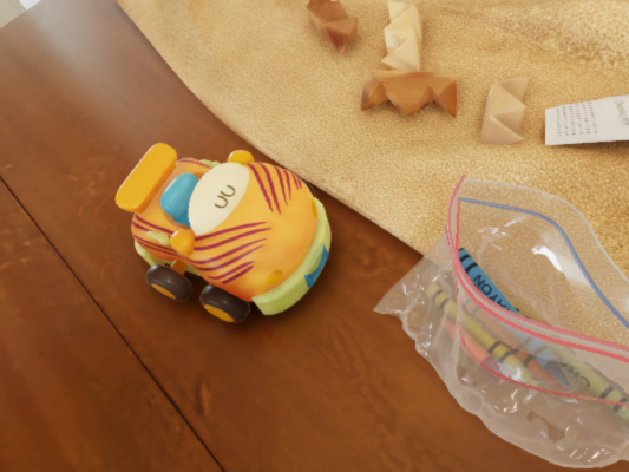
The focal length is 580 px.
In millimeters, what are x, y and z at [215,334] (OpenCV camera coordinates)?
(-59, 58, 345)

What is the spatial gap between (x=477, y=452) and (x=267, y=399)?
11.1 centimetres

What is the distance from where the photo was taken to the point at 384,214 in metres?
0.352

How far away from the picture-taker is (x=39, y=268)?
41.7 cm

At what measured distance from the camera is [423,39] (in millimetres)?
433

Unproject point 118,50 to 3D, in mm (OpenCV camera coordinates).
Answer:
(-186, -177, 555)

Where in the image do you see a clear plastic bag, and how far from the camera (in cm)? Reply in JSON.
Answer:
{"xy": [561, 412], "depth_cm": 22.3}

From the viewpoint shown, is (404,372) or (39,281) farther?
(39,281)

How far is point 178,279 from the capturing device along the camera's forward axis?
344 millimetres

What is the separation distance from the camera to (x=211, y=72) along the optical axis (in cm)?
48.1

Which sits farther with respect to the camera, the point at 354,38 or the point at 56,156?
the point at 56,156

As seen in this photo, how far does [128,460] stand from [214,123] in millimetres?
253

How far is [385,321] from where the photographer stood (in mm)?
320

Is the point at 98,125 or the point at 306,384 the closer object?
the point at 306,384

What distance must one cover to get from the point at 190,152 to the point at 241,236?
160mm

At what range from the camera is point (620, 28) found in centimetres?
35.9

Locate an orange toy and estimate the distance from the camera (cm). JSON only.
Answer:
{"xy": [235, 210], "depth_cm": 31.4}

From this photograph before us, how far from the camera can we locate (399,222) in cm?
34.6

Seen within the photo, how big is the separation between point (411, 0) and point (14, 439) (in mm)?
409
